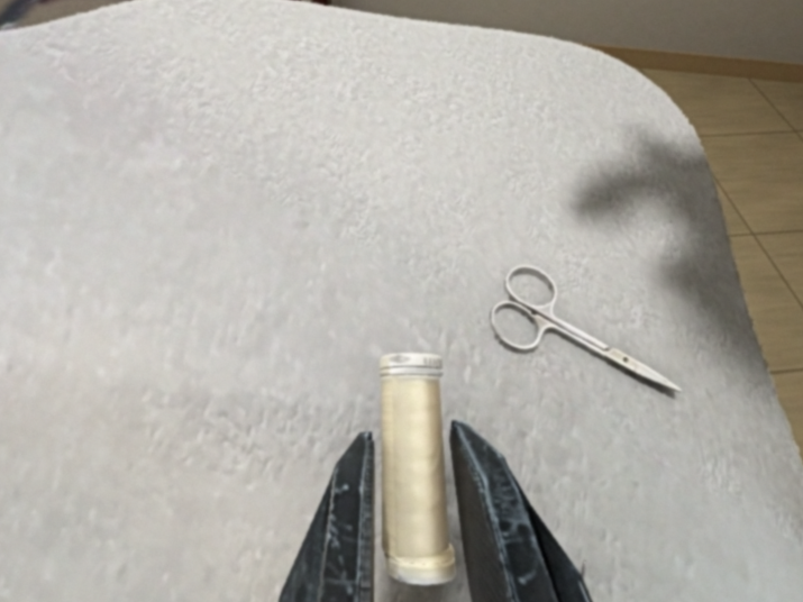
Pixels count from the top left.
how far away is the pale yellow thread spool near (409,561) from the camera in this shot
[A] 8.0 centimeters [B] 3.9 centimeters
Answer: A
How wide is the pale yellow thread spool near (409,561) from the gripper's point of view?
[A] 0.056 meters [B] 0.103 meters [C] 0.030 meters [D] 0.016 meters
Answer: D
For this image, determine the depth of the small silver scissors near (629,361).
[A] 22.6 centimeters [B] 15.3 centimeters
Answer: B
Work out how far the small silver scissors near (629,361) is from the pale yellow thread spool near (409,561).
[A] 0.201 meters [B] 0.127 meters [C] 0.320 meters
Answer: B
